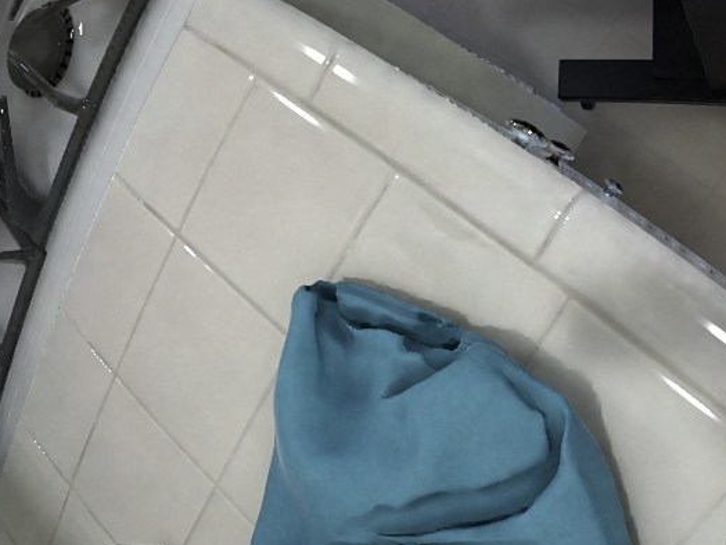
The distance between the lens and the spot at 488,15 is 131.3 centimetres.
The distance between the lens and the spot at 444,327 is 33.1 centimetres.
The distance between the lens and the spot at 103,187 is 49.5 centimetres.
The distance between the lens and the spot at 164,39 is 46.2 centimetres.
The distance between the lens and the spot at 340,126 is 39.1 centimetres.
